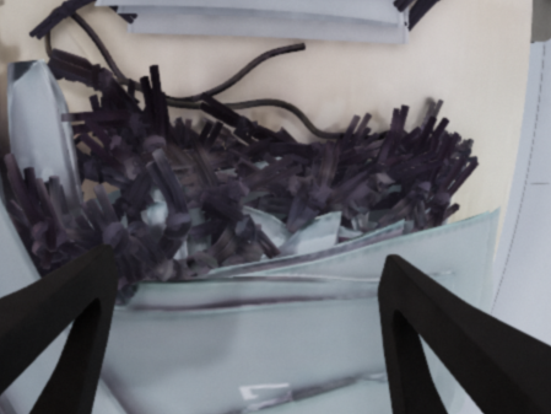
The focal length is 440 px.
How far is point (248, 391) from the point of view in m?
0.18

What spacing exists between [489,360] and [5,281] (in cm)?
15.6

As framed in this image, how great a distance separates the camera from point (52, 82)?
0.15m

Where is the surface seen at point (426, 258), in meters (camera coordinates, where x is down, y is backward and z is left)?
(0.025, -0.190, -0.068)

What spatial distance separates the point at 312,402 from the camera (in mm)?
183

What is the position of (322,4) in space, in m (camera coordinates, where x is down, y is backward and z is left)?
(-0.108, -0.217, -0.026)

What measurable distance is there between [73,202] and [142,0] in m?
0.12

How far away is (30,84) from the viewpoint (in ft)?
0.48

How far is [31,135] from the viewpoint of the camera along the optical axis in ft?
0.50

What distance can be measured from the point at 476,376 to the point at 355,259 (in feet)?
0.38

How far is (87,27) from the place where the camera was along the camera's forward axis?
0.714ft

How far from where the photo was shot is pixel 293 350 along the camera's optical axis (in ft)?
0.59

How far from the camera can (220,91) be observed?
24.5cm

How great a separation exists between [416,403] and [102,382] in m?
0.12

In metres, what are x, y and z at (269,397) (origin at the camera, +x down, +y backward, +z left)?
(0.084, -0.182, 0.002)

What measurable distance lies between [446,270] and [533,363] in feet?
0.48

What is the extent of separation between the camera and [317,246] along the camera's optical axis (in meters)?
0.20

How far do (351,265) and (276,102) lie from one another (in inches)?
4.46
